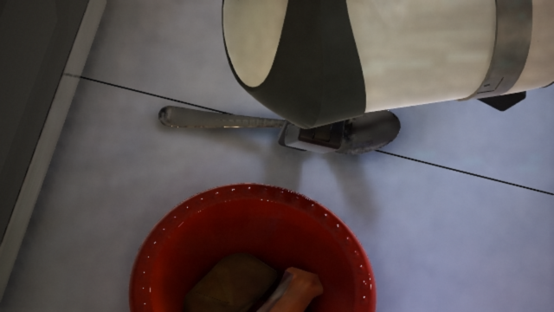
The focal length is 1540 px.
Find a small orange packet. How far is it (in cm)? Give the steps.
Pixel: (289, 288)
Endpoints: (277, 286), (306, 307)
Size in the image = √((306 − 277)² + (307 − 286)²) = 36 px
True size ≈ 2.2 cm
Distance = focal length × true size ÷ size in the image = 1540 × 2.2 ÷ 36 = 94.1 cm
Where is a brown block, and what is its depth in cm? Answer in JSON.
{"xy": [220, 283], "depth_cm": 97.6}
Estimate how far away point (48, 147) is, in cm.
99.1
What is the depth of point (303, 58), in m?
0.69
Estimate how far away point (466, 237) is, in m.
1.01
